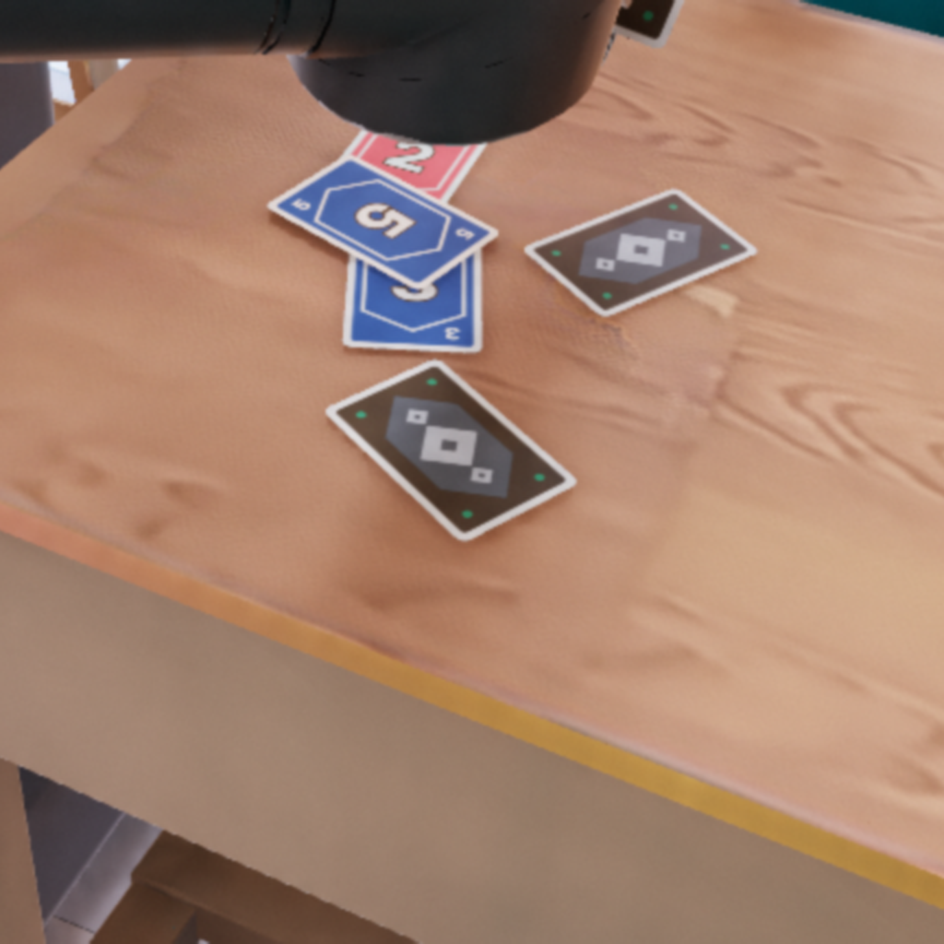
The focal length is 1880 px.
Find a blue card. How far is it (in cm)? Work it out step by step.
Pixel: (392, 315)
Opposite edges: (345, 301), (480, 301)
Size in pixels = 480 - 345 = 135 px
Real size ≈ 5.3 cm
Distance = focal length · real size / size in pixels = 1880 · 5.3 / 135 = 73.8 cm
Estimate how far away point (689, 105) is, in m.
0.862
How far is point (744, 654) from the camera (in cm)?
62.0
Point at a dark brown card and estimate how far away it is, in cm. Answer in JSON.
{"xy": [435, 444], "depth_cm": 68.4}
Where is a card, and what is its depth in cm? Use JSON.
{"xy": [658, 263], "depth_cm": 76.9}
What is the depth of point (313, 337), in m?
0.728
